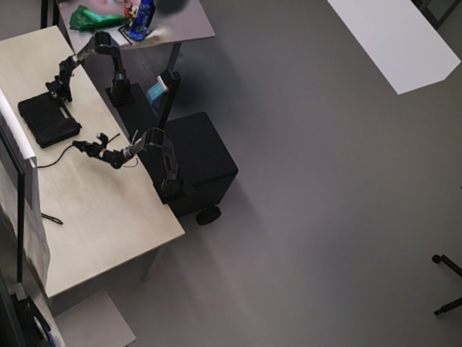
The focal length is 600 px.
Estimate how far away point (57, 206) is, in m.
2.789
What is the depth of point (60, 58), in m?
3.229
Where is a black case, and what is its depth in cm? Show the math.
Location: (50, 115)
Edges: (29, 129), (66, 107)
Apparent size = √((66 − 29)² + (129 − 107)²) = 43 px
True size ≈ 22.2 cm
Distance from the camera = focal length × true size / apparent size = 600 × 22.2 / 43 = 309.8 cm
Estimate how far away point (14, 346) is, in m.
2.068
